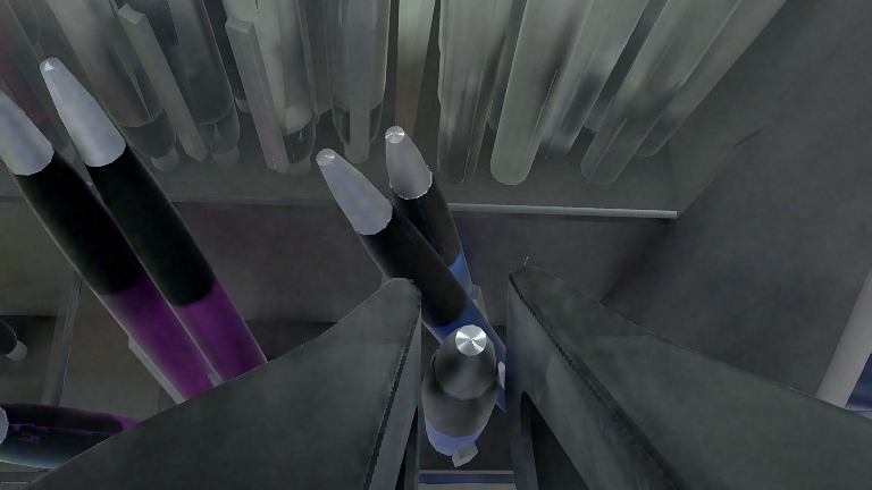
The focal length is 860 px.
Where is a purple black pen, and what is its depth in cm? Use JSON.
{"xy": [224, 326], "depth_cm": 17.8}
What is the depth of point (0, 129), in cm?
12.4
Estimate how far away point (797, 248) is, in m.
0.138
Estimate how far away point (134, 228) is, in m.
0.150
